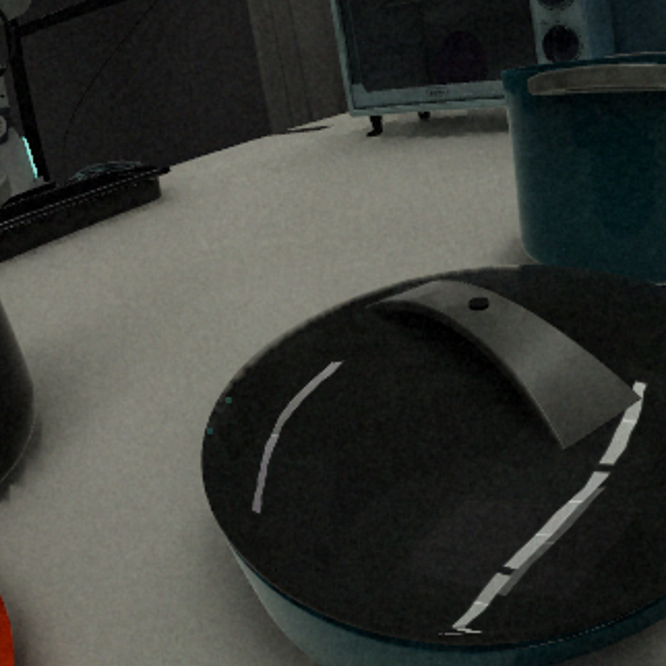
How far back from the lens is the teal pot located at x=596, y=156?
about 16.2 cm

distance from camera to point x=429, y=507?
about 7.2 cm

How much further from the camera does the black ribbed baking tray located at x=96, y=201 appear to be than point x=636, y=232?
about 29.7 cm

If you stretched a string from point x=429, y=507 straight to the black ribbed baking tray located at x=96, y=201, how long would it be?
about 47.6 cm

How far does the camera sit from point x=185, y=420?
about 16.7 cm

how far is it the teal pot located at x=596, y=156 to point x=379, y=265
about 11.7 cm

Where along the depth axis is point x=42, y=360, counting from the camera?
about 22.2 cm

